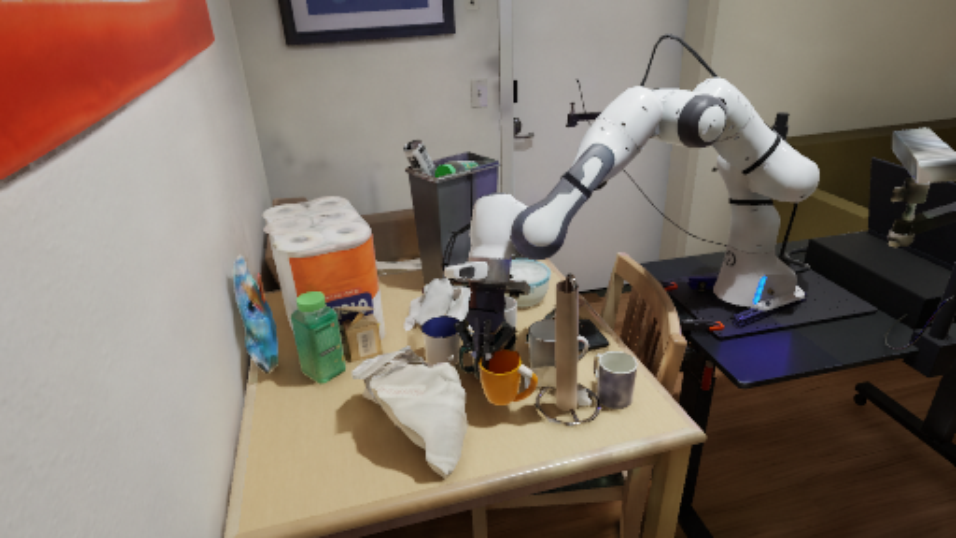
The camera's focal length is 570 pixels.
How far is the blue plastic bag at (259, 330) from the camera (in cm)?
130.5
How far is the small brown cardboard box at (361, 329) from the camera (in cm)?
131.4
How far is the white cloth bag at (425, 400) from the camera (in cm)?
111.0
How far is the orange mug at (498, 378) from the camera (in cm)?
112.9
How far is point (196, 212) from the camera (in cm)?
114.0
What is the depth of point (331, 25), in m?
2.116
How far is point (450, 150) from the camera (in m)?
2.447
